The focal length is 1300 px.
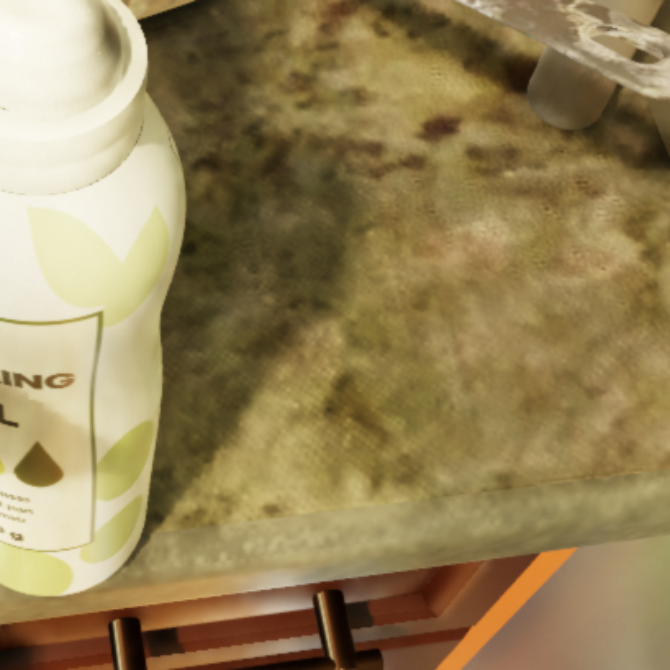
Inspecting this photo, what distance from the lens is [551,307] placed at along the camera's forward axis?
42.8 centimetres

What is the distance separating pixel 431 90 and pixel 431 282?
0.080 m

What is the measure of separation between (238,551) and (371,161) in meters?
0.147

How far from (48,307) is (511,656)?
535mm

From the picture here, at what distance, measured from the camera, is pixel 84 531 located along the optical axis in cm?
31.0

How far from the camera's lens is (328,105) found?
1.489 feet

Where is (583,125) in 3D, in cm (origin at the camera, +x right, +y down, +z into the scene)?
(8.6, -7.3, 46.5)

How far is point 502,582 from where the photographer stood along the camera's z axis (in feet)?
1.749

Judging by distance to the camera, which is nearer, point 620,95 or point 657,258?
point 657,258

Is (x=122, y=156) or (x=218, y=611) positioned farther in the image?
(x=218, y=611)

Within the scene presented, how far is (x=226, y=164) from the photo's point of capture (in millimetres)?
434

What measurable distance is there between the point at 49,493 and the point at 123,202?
0.096 meters

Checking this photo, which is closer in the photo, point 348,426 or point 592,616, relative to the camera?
point 348,426

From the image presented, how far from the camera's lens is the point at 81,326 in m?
0.225

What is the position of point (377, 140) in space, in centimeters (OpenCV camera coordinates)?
(1.4, -6.6, 45.0)

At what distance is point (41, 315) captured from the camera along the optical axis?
8.61 inches

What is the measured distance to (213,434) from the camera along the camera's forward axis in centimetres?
38.3
